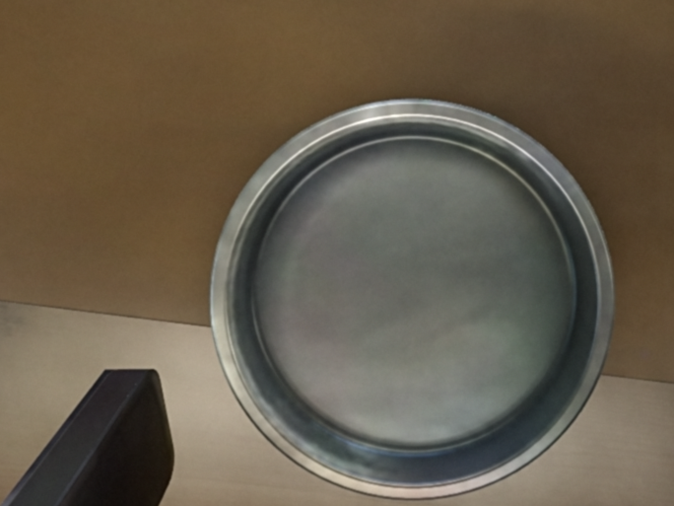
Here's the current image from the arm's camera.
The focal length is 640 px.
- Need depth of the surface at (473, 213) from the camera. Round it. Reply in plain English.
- The surface at (473, 213) has a depth from the camera of 11 cm.
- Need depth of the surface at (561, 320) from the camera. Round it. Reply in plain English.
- The surface at (561, 320) has a depth from the camera of 11 cm.
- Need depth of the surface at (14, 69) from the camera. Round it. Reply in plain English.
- The surface at (14, 69) has a depth from the camera of 17 cm.
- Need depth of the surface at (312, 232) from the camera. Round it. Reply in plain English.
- The surface at (312, 232) has a depth from the camera of 11 cm.
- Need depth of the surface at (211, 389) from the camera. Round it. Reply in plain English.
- The surface at (211, 389) has a depth from the camera of 31 cm.
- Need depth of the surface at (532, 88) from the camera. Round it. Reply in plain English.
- The surface at (532, 88) has a depth from the camera of 15 cm.
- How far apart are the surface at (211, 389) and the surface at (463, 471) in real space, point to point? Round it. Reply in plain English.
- The direct distance between the surface at (211, 389) and the surface at (463, 471) works out to 22 cm.
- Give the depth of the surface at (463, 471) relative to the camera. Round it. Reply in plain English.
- The surface at (463, 471) has a depth from the camera of 11 cm.
